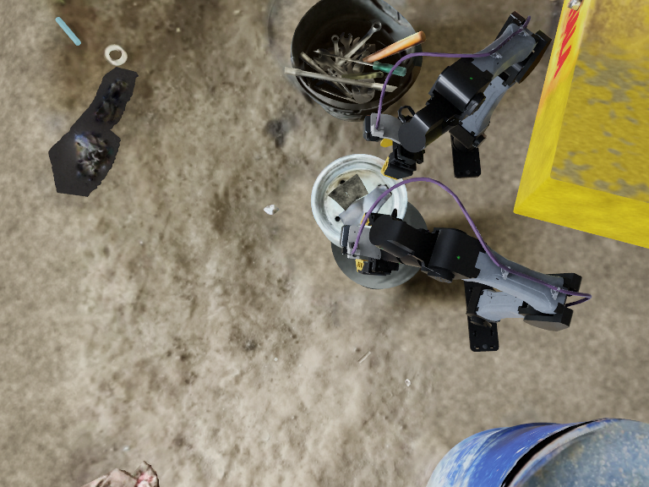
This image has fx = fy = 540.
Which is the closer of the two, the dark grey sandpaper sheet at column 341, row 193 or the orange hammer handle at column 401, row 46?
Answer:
The dark grey sandpaper sheet.
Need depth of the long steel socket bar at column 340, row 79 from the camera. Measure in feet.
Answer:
4.6ft.
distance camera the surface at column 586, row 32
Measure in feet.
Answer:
4.0ft.
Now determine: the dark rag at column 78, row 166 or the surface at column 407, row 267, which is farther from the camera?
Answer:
The dark rag at column 78, row 166.
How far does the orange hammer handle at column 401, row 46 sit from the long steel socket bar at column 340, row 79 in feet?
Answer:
0.6ft.
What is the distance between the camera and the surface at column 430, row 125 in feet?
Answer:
3.0ft.
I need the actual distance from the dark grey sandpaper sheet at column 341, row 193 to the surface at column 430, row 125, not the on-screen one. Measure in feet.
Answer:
1.0ft.
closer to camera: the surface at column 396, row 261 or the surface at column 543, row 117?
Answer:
The surface at column 396, row 261.
